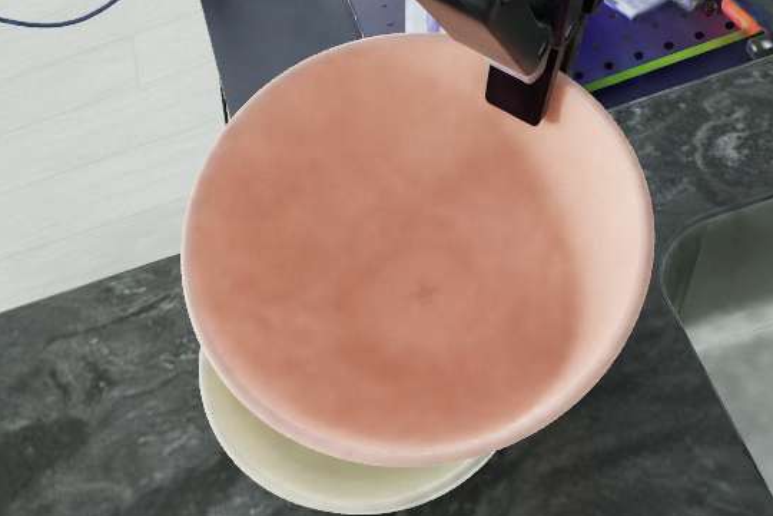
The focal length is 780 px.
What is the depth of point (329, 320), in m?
0.308
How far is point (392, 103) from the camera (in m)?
0.295
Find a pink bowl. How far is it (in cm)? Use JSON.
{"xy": [329, 230], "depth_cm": 31.5}
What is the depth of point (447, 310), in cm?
30.7
